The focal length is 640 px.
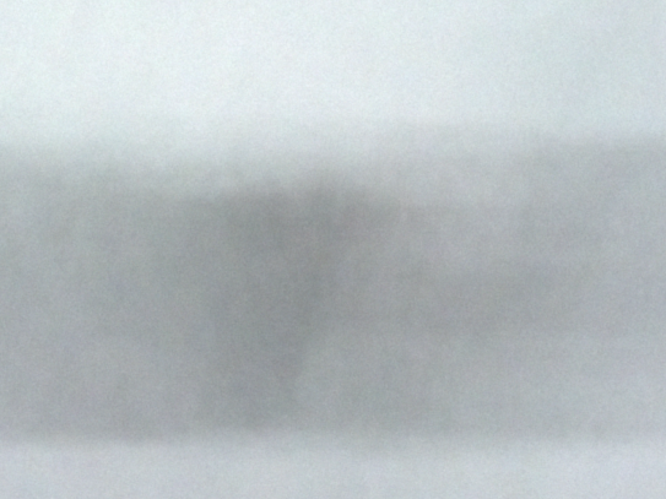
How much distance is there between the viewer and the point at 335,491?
147 millimetres

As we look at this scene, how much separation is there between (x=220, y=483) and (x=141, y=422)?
0.080ft

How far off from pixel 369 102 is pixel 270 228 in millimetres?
28

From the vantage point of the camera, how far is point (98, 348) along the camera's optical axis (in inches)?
4.85

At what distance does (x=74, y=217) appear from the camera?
11.2 centimetres

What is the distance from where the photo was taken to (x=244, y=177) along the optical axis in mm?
113

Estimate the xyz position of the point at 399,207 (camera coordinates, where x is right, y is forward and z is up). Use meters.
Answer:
(0.011, 0.120, 0.007)

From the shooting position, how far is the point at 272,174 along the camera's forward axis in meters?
0.114

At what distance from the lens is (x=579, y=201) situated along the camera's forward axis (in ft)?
0.409

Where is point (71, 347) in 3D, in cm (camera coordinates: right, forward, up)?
(-5.3, 12.2, -2.0)

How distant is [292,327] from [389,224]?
0.028 metres

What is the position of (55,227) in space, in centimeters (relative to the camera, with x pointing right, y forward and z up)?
(-5.1, 11.2, 0.4)

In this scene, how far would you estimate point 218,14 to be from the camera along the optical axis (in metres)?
0.102

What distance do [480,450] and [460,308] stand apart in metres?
0.038

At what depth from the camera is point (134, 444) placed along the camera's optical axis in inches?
5.28

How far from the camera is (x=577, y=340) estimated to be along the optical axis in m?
0.137
